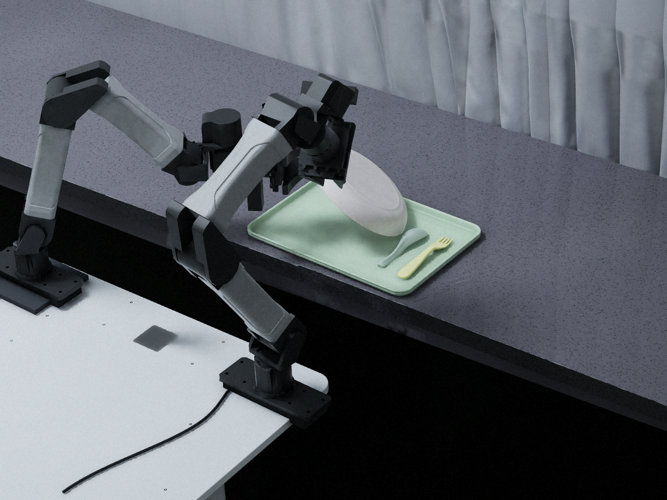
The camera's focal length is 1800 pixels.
Query: Could you estimate how far the pale green spoon at column 405, row 240 is from the camera?
Result: 327 cm or so.
Query: depth from camera for the yellow fork at column 412, row 267
Result: The camera is 320 cm from the yellow fork at column 412, row 267.
Query: Please identify which of the point at column 188, row 434 and the point at column 524, row 119 is nearest the camera.
Result: It looks like the point at column 188, row 434 is nearer.
